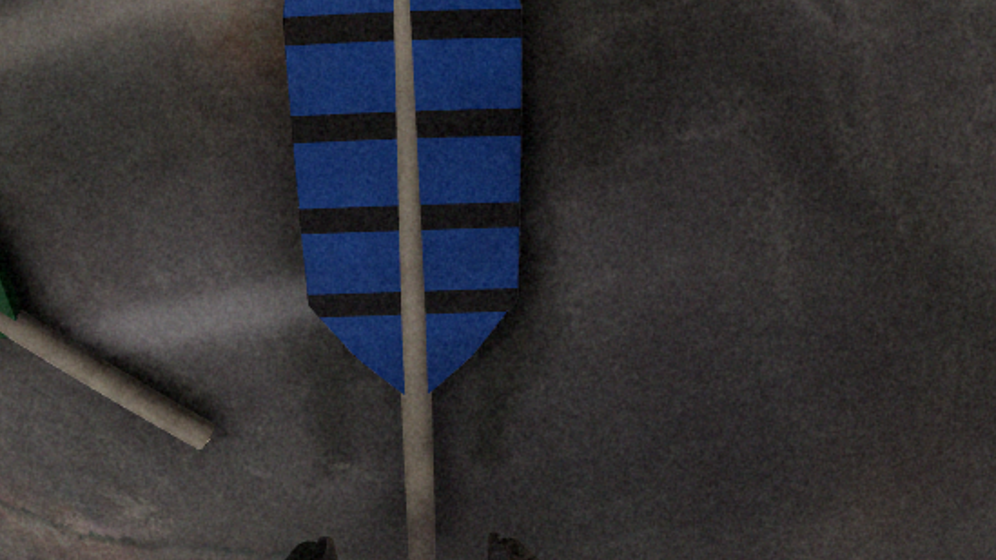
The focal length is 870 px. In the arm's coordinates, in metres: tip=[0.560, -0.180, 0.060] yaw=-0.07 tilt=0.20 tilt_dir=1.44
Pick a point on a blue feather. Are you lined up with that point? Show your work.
Blue feather: at (429, 31)
Spot straight below the gripper: (410, 476)
Gap right in the image ≈ 0.006 m
Gap up in the image ≈ 0.075 m
Image right, in the arm's axes = (cos(yaw), sin(yaw)) = (cos(-0.07), sin(-0.07)) = (0.998, -0.070)
Image up, in the arm's axes = (-sin(yaw), cos(yaw)) = (0.070, 0.998)
Move = gap right * image right + gap up * image up = 0.006 * (0.998, -0.070) + 0.075 * (0.070, 0.998) = (0.011, 0.074) m
New position = tip + move = (0.560, -0.180) + (0.011, 0.074) = (0.571, -0.106) m
Distance to move = sqrt(0.011^2 + 0.074^2) = 0.075 m
Lined up (within 0.02 m)? 0.075 >= 0.02, so no
